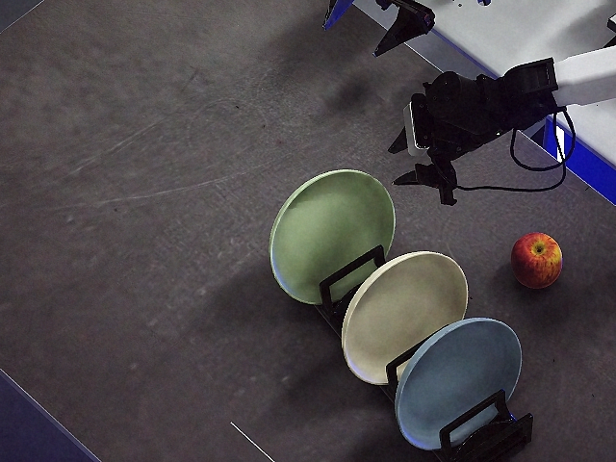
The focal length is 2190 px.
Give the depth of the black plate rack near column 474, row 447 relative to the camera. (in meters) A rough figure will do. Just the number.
2.9
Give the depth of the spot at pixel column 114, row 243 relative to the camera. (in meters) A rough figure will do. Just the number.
3.1
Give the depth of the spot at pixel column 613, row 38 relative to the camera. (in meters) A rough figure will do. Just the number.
3.2
